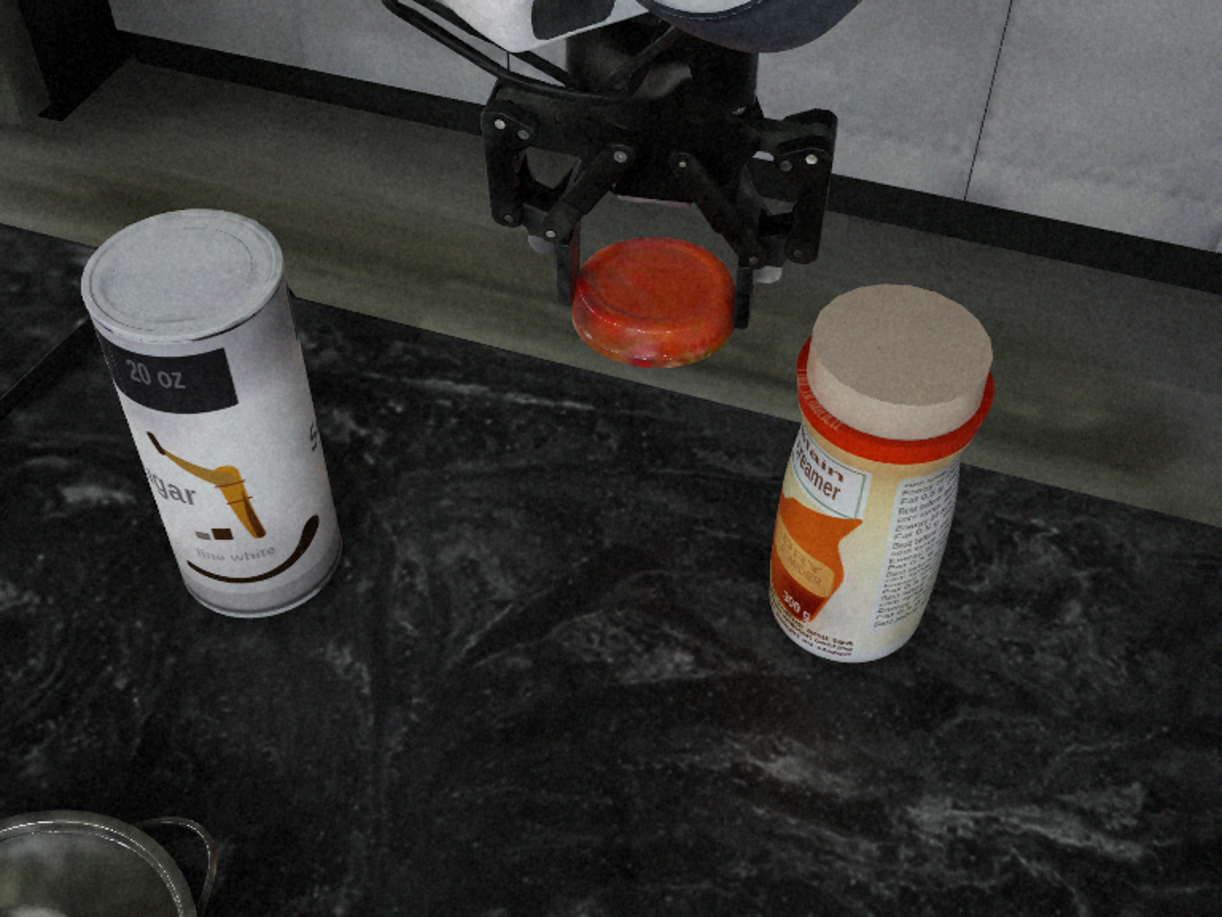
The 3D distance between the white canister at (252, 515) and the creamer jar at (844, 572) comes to 254 mm.
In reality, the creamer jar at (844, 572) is 70 mm wide.
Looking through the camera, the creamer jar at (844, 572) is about 587 mm away.
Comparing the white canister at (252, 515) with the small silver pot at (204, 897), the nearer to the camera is the small silver pot.
